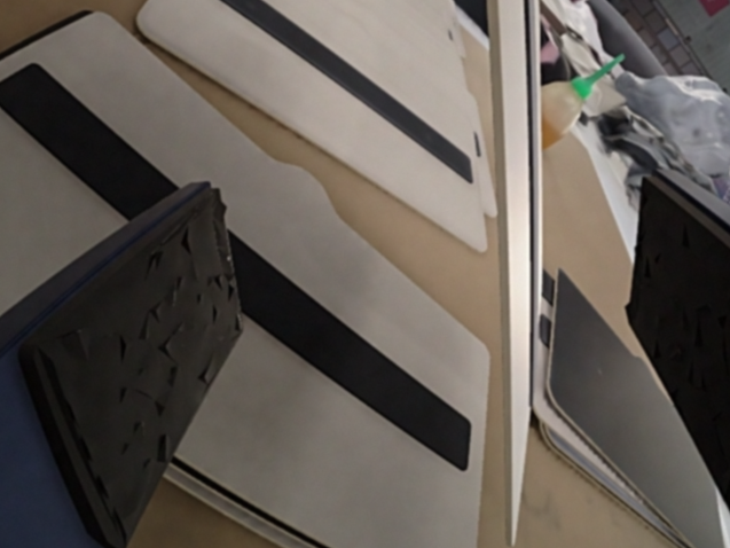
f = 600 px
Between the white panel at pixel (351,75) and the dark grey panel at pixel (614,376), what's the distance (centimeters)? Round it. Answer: 31 centimeters
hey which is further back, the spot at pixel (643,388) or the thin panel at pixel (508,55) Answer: The spot at pixel (643,388)
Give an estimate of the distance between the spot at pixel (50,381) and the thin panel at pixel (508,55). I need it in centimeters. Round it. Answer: 9 centimeters
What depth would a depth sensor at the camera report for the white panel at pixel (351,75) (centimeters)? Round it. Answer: 40 centimeters
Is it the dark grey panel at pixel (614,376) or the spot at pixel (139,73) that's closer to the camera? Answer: The spot at pixel (139,73)
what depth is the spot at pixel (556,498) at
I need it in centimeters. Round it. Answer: 32 centimeters
